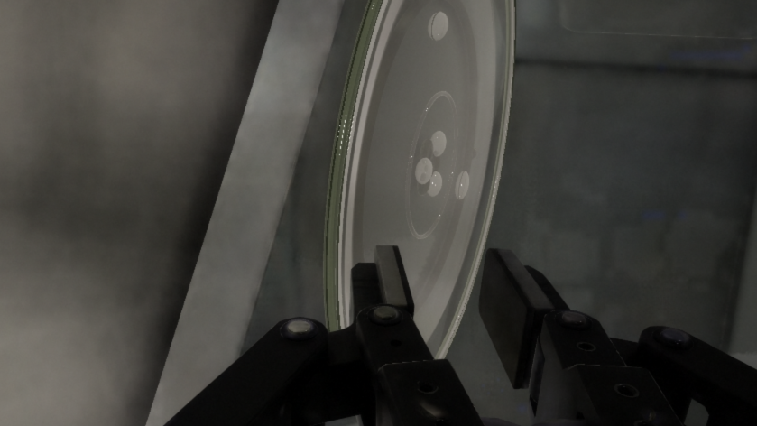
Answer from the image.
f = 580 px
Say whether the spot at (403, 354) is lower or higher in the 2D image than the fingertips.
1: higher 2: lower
2
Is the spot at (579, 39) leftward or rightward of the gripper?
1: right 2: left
1
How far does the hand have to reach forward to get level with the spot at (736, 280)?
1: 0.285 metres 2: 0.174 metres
2
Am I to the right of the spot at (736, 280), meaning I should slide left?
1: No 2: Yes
1
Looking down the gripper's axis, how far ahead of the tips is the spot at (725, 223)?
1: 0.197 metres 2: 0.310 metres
1
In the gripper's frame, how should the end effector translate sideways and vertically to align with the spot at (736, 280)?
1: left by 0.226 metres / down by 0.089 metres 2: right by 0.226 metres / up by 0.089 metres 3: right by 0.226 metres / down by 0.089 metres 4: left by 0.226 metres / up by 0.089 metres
3
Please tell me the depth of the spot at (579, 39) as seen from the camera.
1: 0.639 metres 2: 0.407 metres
2
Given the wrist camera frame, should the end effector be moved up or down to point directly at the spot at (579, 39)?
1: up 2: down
1
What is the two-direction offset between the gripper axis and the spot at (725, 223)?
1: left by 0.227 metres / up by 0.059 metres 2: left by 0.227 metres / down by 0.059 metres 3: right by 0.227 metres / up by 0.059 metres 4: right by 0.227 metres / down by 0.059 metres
4
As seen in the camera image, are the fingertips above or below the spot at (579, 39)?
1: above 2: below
2
